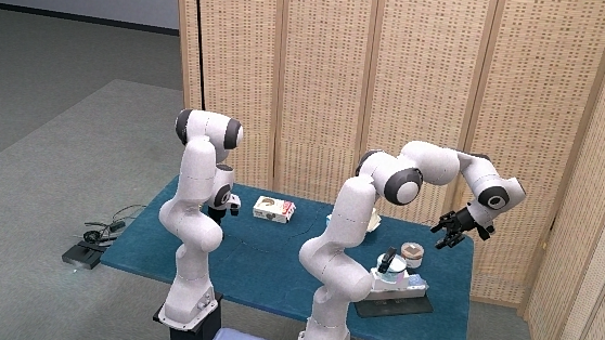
Which is the far one, the spot at (x=244, y=152) or the spot at (x=217, y=319)?
the spot at (x=244, y=152)

Seen from the camera, which is farther off, the black box at (x=80, y=253) or the spot at (x=568, y=97)?
the black box at (x=80, y=253)

Need the farther of the spot at (x=304, y=54) and the spot at (x=486, y=16) from the camera.
the spot at (x=304, y=54)

From this vantage point, how far off is the spot at (x=501, y=182)?
1.82 m

